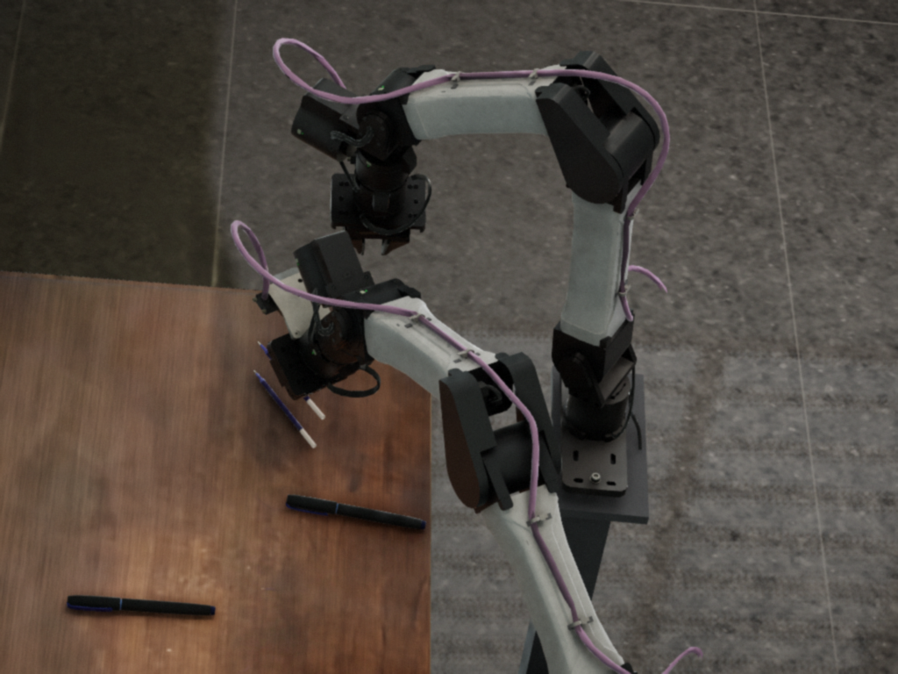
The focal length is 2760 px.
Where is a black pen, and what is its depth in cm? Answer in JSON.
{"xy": [358, 514], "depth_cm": 291.5}
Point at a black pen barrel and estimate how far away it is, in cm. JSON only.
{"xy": [187, 607], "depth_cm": 280.0}
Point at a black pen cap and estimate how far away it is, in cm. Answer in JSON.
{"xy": [102, 601], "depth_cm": 279.2}
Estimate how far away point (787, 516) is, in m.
3.99
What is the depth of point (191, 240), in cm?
425.3
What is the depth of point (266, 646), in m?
2.79
